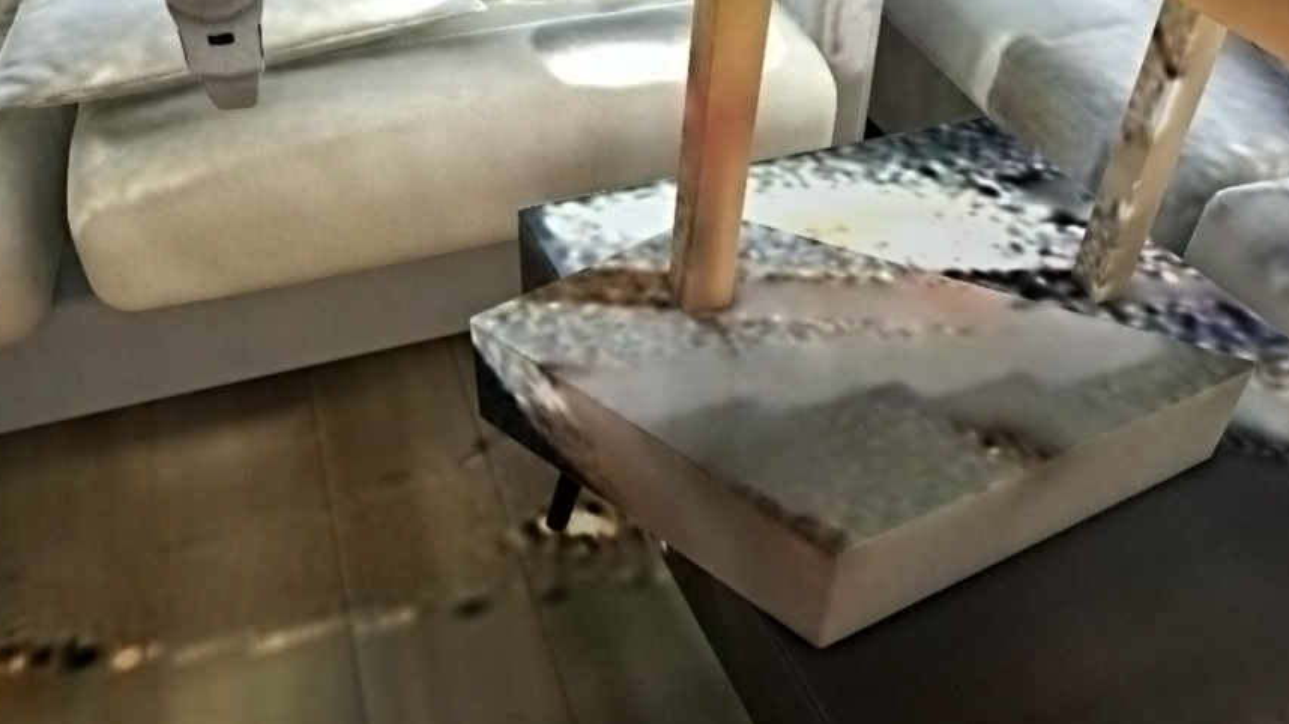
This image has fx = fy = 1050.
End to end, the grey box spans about 439 mm.
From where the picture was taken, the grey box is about 688 mm away.
